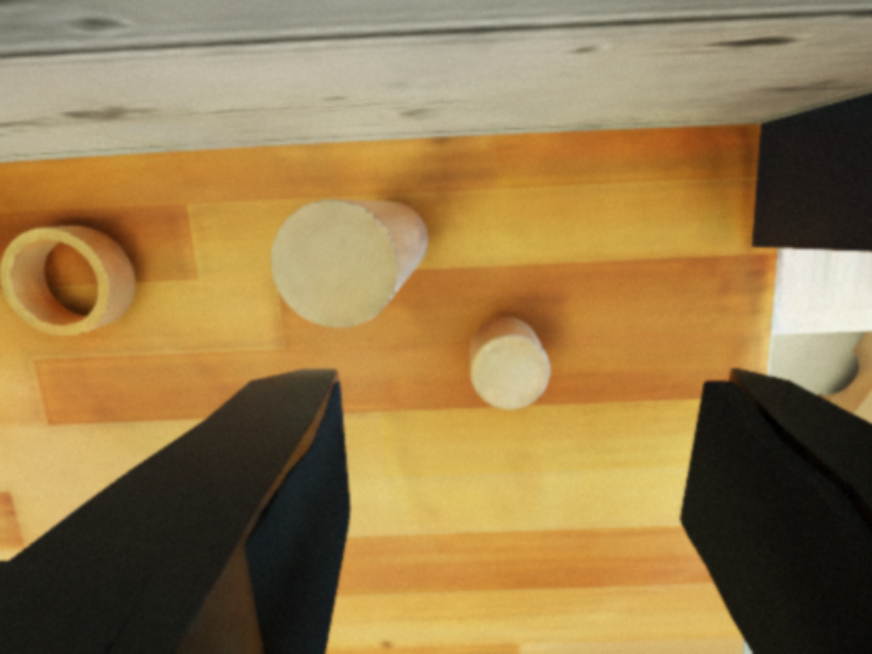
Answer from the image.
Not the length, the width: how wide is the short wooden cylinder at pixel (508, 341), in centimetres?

About 2.8 centimetres across.

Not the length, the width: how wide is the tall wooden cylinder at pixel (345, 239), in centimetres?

About 2.8 centimetres across.

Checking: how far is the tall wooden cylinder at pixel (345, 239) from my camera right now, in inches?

It's roughly 4.5 inches from the lens.

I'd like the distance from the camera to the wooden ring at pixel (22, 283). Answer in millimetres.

Estimated at 196 millimetres.

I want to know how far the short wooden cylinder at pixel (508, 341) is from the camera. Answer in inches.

Maybe 7.1 inches.

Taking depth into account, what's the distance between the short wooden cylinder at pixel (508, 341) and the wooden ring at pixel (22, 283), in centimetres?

It comes to 18.6 centimetres.

